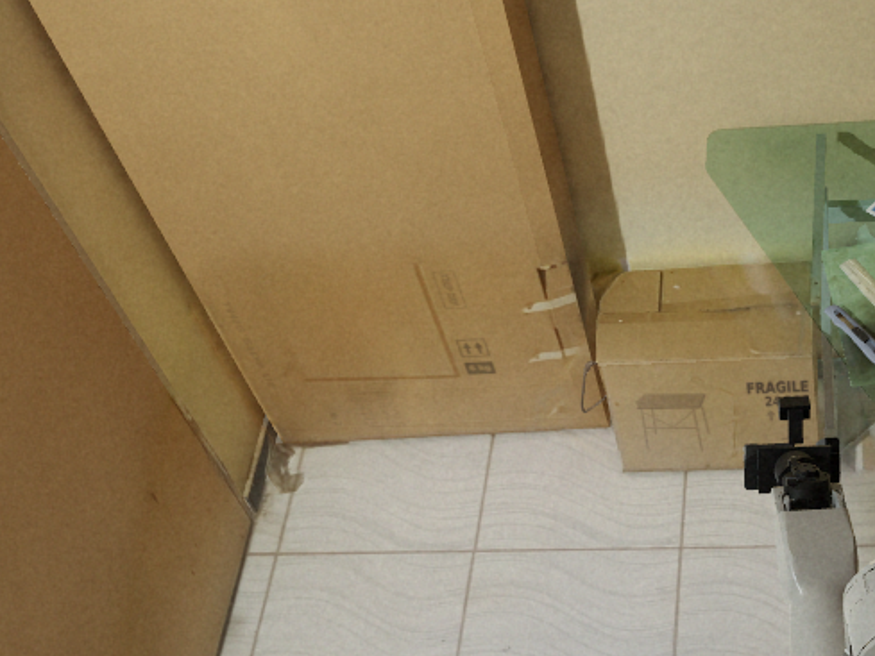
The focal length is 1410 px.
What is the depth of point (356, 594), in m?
3.013
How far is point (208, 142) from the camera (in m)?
2.503
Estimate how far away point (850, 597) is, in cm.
128.3
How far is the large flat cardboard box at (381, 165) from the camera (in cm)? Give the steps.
Real size ~ 78.9 cm
Edges: (154, 219), (554, 125)
Size in pixels = sqrt((554 - 154)**2 + (219 - 125)**2) = 411 px
Distance from the camera = focal length * real size / size in pixels = 1410 * 78.9 / 411 = 270.7 cm
